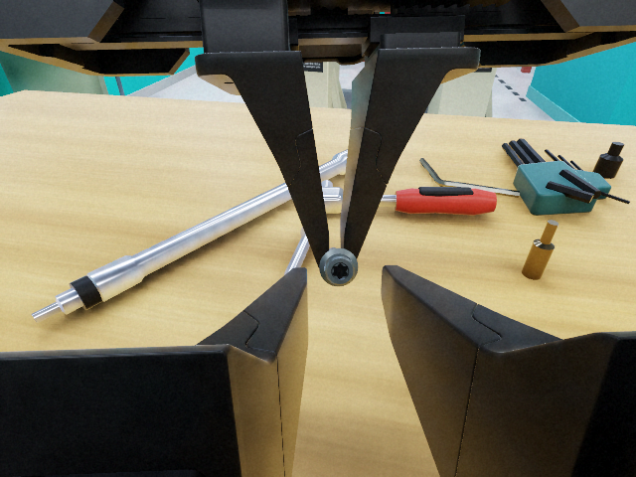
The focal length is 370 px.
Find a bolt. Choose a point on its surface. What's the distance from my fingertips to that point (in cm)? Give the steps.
Where the fingertips would meet: at (344, 283), depth ≈ 11.1 cm
Bolt: at (338, 260), depth ≈ 11.9 cm
Forward = object depth - fingertip depth = 11.9 - 11.1 = 0.8 cm
Right of the fingertips ≈ -0.1 cm
Down from the fingertips ≈ -0.6 cm
Straight-line distance = √(forward² + right² + down²) = √(0.8² + (-0.1)² + (-0.6)²) = 1.0 cm
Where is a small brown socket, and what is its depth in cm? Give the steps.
Pixel: (532, 262)
Opposite edges: (529, 279), (554, 220)
Apparent size = √((554 - 529)² + (279 - 220)²) = 64 px
Real size ≈ 4.1 cm
Distance from the camera = focal length × real size / apparent size = 370 × 4.1 / 64 = 23.7 cm
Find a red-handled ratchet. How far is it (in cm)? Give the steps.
Pixel: (474, 204)
Opposite edges: (437, 212), (438, 187)
Apparent size = √((438 - 437)² + (212 - 187)²) = 25 px
Real size ≈ 2.0 cm
Distance from the camera = focal length × real size / apparent size = 370 × 2.0 / 25 = 29.6 cm
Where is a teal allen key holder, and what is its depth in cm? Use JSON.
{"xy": [561, 179], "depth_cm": 31.7}
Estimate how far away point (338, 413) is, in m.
0.17
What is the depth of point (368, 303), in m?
0.22
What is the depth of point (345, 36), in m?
0.12
